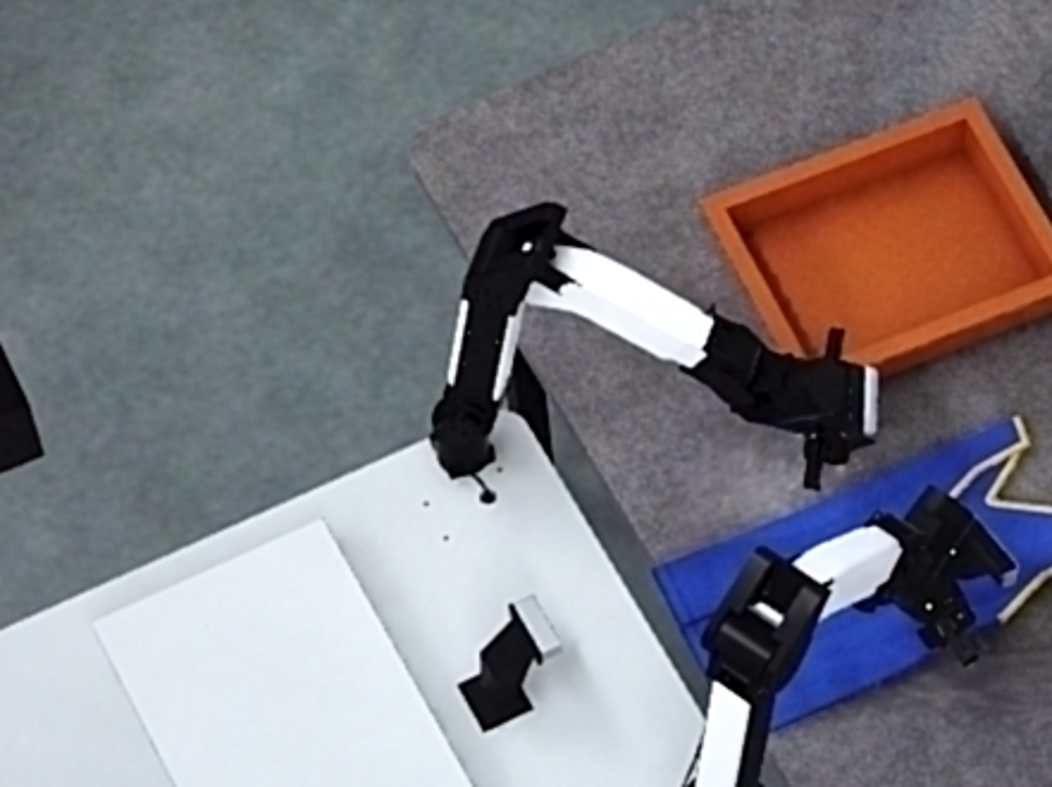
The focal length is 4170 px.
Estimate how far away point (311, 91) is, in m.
5.809
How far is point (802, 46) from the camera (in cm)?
490.4
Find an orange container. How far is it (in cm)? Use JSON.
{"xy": [807, 237], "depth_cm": 475.3}
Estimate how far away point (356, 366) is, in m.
5.566
